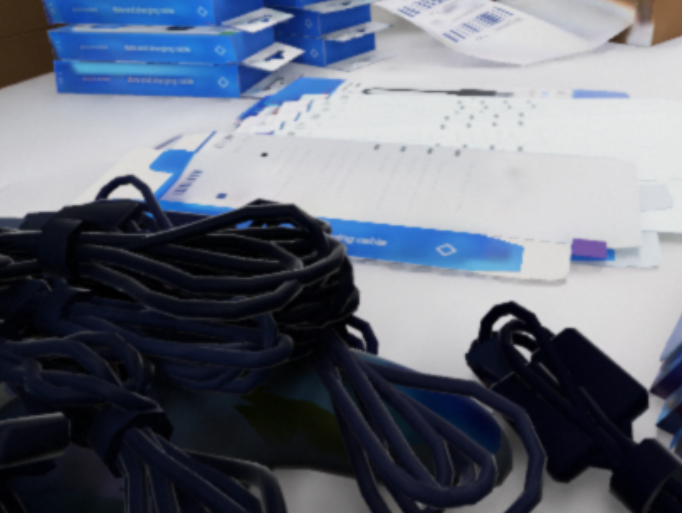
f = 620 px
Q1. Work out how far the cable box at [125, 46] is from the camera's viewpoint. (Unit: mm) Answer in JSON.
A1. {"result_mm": 438}

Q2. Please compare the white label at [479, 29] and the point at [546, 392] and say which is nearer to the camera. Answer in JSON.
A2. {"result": "point at [546, 392]"}

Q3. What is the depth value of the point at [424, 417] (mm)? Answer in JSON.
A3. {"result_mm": 136}

